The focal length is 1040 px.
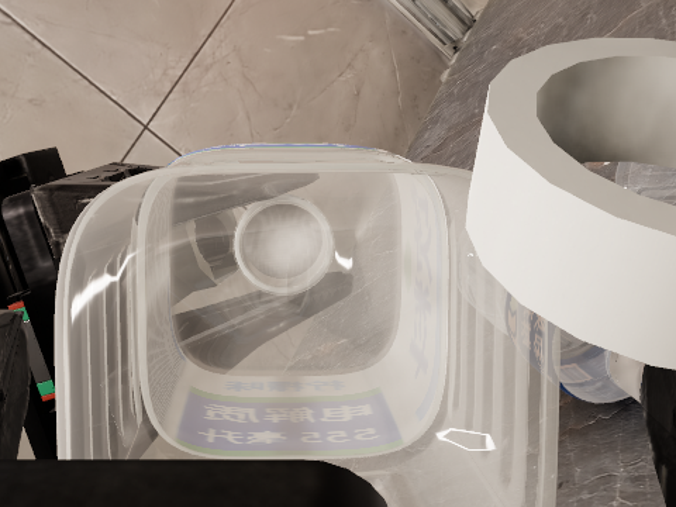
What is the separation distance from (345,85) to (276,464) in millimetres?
900

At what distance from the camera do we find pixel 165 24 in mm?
869

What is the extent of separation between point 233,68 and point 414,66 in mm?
196

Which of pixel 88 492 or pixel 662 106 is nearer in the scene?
pixel 662 106

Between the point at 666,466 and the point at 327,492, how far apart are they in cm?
8.7

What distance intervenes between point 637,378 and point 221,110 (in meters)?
0.553

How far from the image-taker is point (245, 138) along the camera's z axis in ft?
2.928

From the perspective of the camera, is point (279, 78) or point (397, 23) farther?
point (397, 23)

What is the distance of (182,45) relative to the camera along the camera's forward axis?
2.868 feet

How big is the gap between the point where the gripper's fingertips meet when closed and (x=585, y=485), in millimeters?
328

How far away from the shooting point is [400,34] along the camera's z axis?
3.280 ft

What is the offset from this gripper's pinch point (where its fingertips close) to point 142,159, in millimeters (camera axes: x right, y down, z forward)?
(-158, -91, 687)

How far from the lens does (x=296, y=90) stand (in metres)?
0.927

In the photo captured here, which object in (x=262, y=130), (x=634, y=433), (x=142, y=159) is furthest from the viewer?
(x=262, y=130)

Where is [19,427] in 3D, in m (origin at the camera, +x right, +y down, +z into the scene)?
(-0.046, 0.025, 0.148)

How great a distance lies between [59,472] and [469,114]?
2.493ft

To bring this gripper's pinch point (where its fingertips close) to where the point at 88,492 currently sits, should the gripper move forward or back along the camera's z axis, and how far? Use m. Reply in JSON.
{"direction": "back", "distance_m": 0.084}

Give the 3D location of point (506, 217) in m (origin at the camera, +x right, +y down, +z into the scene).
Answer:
(0.003, -0.001, 0.020)

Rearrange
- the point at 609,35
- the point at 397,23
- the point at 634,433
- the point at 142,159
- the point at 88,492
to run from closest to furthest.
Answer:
1. the point at 88,492
2. the point at 634,433
3. the point at 609,35
4. the point at 142,159
5. the point at 397,23

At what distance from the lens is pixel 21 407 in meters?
0.150

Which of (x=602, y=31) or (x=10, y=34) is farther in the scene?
(x=10, y=34)

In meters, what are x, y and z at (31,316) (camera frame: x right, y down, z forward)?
(-0.089, 0.018, 0.302)

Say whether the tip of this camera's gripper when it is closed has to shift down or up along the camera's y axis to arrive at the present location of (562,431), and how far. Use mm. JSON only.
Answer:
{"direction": "down", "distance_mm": 67}

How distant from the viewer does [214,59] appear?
88.9 cm

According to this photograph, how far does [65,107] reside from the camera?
81.2cm

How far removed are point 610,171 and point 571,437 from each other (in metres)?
0.184

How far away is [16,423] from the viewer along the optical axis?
5.79 inches
